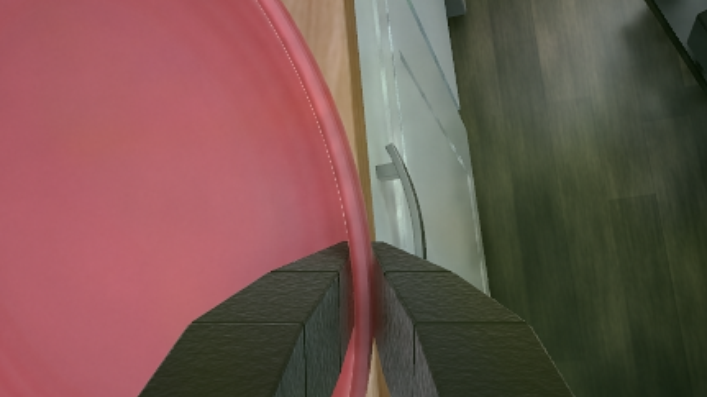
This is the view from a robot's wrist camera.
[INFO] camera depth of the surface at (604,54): 1266 millimeters.
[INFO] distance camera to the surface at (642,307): 1173 millimeters.
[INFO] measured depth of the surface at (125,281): 208 millimeters.
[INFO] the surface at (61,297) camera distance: 224 millimeters.
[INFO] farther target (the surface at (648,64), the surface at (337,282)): The surface at (648,64).
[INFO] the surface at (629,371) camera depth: 1160 millimeters.
